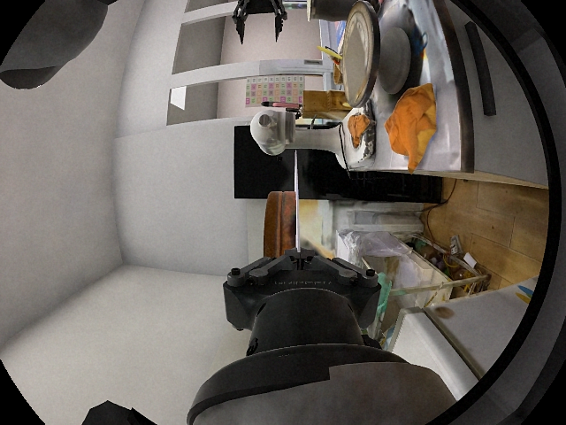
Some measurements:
Between the cake turntable at pixel (363, 60) and the translucent plastic sheet at pixel (390, 247), the one that comes first in depth is the cake turntable.
Between the orange cloth at pixel (408, 117) and the white stand mixer at pixel (263, 129), the one that comes first in depth is the orange cloth.
Between the point at (322, 217) and the power socket at pixel (454, 243), the one that comes first in depth is the power socket at pixel (454, 243).
Between the point at (225, 222) and the point at (465, 112), the one that comes first in depth is the point at (465, 112).
Between the point at (48, 197) and the point at (312, 272), the one that comes first in depth is the point at (312, 272).
Between the point at (478, 211) and the point at (409, 127), the one that comes first in depth is the point at (409, 127).
